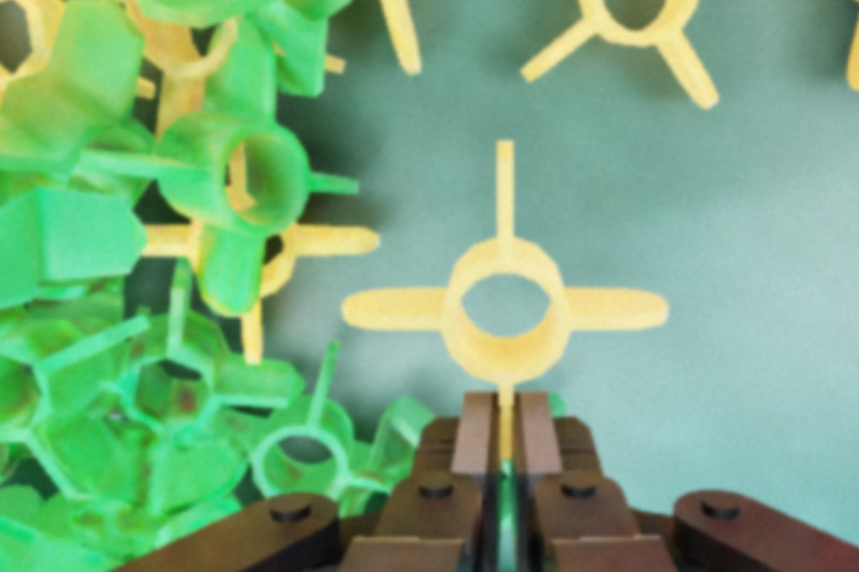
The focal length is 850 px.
What is the depth gap between the gripper fingertips and the green connector located at column 180, row 175, along the approach direction only?
13 millimeters.
As the gripper's camera sees it, which way, up or down, to aim at the green connector located at column 180, row 175?
a: down
b: up
b: up
Would you say the green connector located at column 180, row 175 is left or right of the gripper?
a: left
b: right
a: left
